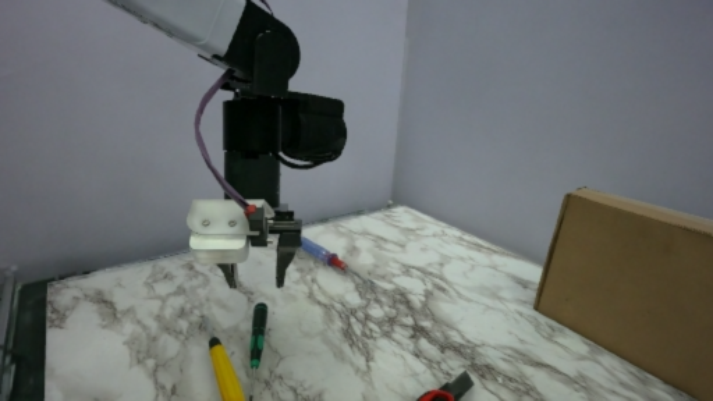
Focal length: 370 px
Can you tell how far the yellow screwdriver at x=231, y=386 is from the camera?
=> 0.354 meters
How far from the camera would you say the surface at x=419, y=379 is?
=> 0.405 meters
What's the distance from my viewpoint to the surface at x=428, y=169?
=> 0.877 meters
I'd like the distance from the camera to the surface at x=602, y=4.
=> 0.555 meters
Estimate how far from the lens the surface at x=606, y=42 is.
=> 0.557 meters
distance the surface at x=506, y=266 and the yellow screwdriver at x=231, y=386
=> 0.504 meters
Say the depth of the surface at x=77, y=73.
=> 0.524 meters
